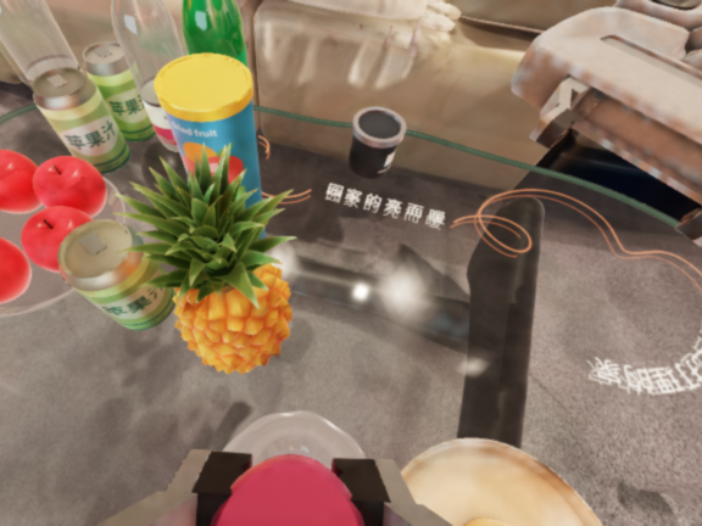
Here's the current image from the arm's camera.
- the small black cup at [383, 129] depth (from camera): 42.9 cm
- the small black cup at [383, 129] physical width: 6.2 cm
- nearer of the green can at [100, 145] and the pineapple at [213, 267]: the pineapple
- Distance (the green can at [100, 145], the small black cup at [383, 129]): 35.6 cm
